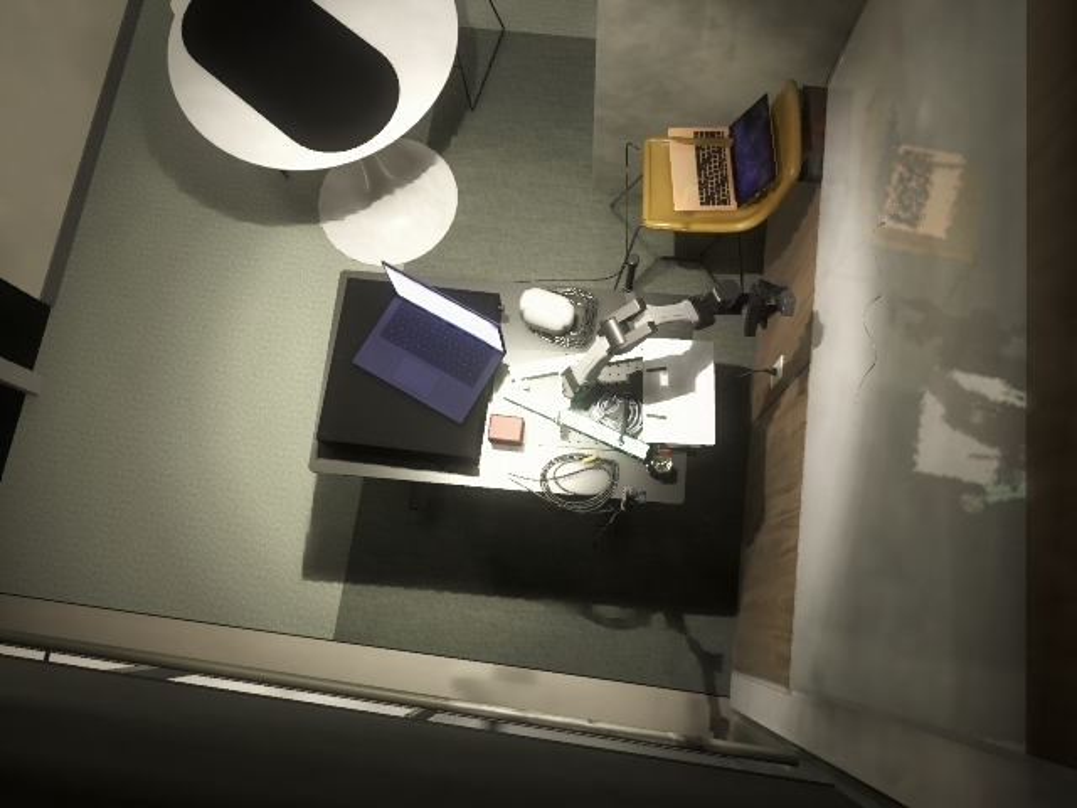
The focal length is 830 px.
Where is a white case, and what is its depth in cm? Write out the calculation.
Position in the image: (537, 312)
Edge pixels: (519, 304), (573, 318)
Span in the image = √((573 − 519)² + (318 − 304)²) = 56 px
Actual span ≈ 15.8 cm
Depth = focal length × actual span ÷ span in the image = 830 × 15.8 ÷ 56 = 234.2 cm
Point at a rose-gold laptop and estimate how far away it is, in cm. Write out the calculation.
Position in the image: (702, 167)
Edge pixels: (669, 161), (773, 148)
Span in the image = √((773 − 669)² + (161 − 148)²) = 105 px
Actual span ≈ 34.5 cm
Depth = focal length × actual span ÷ span in the image = 830 × 34.5 ÷ 105 = 272.7 cm
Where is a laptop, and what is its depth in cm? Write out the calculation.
Position in the image: (419, 357)
Edge pixels: (380, 317), (489, 380)
Span in the image = √((489 − 380)² + (380 − 317)²) = 126 px
Actual span ≈ 35.6 cm
Depth = focal length × actual span ÷ span in the image = 830 × 35.6 ÷ 126 = 234.5 cm
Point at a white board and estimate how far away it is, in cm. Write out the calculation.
Position in the image: (667, 413)
Edge pixels: (679, 340), (679, 443)
Span in the image = 443 − 340 = 103 px
Actual span ≈ 29.9 cm
Depth = focal length × actual span ÷ span in the image = 830 × 29.9 ÷ 103 = 240.9 cm
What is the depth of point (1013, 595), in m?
1.133
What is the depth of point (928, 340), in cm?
155.4
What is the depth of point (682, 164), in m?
2.773
